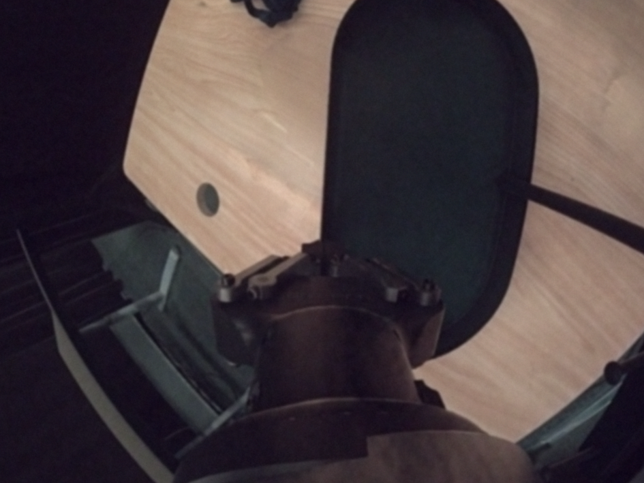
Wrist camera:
Q: Looking at this photo, what's the depth of the point at x=41, y=204? Report lengths in millimeters.
A: around 1166 millimetres
Q: Who's closer to the camera, the dark blue bow tie at pixel x=274, y=1 or the point at x=237, y=304?
A: the point at x=237, y=304
Q: Distance, the dark blue bow tie at pixel x=274, y=1 to the point at x=43, y=402? Report lengths in millimeters.
A: around 2050 millimetres
Q: Report the depth value at the point at x=58, y=51. Report lengths in millimeters.
A: around 839 millimetres
Q: The point at x=451, y=290 — depth? Report lengths in millimeters.
A: around 263 millimetres
Q: Please compute the straight-line distance between the point at x=41, y=204 and the point at x=58, y=51. Report lengths in millimeters.
A: around 731 millimetres
Q: Does the camera see the point at x=43, y=402 at a greater distance than the point at x=1, y=224?
A: yes
